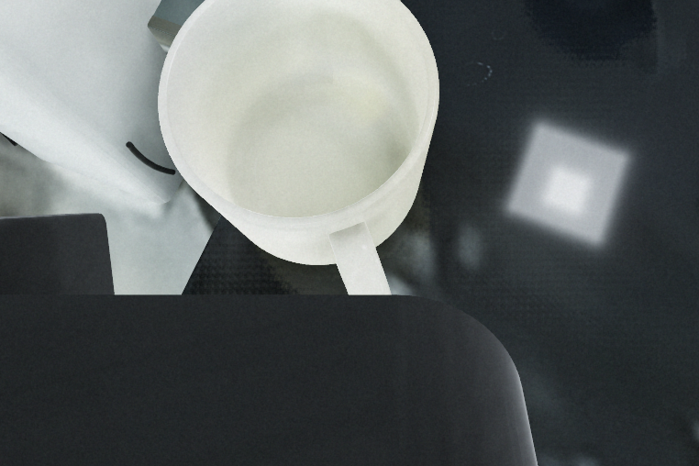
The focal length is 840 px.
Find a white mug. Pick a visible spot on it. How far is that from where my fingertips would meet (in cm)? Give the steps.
Where the fingertips would meet: at (424, 247), depth ≈ 11.9 cm
White mug: at (282, 105), depth ≈ 34.2 cm
Ahead = object depth - fingertip depth = 34.2 - 11.9 = 22.3 cm
Right of the fingertips ≈ -5.6 cm
Down from the fingertips ≈ -2.6 cm
Distance = √(ahead² + right² + down²) = √(22.3² + (-5.6)² + (-2.6)²) = 23.1 cm
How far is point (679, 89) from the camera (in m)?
0.36
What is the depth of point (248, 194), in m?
0.33
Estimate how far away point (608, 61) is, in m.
0.36
